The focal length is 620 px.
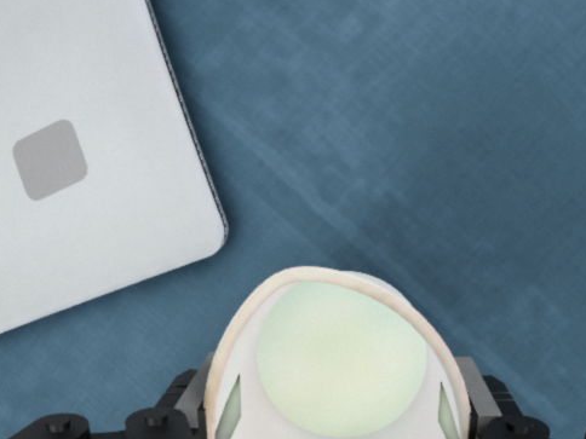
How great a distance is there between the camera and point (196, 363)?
0.844ft

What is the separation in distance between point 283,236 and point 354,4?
0.10 m

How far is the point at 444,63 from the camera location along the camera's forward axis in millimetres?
232

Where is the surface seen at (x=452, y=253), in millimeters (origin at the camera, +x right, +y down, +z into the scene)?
(63, 13, 242)

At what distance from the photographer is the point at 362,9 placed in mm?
231

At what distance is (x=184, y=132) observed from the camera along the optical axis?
0.757 feet

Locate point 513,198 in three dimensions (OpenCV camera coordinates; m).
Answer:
(0.087, -0.009, 0.236)

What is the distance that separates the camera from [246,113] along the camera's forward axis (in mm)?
241

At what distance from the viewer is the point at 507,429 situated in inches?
4.15

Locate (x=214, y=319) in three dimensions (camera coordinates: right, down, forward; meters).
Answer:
(-0.032, 0.041, 0.254)

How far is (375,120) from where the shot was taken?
237mm

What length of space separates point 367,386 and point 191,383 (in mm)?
74

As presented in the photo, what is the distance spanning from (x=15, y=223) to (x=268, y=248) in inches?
4.17

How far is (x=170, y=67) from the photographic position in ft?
0.76

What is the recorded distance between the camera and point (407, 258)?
24.3cm
